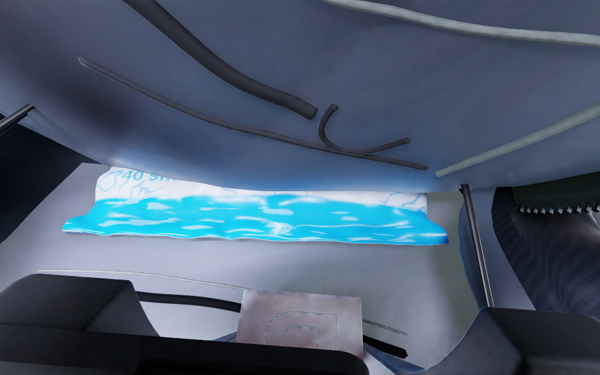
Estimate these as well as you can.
**Give me the depth of point (x=125, y=180). In inches, please. Leave out the unit.**
7.1

**Taking point (x=379, y=14) as the closer one, how much farther is point (x=211, y=211)? In inches, please. Leave out the unit.**
4.4

**how far away is point (x=17, y=162) from the camera in this shot
In inches, please. Leave out the unit.**
7.7

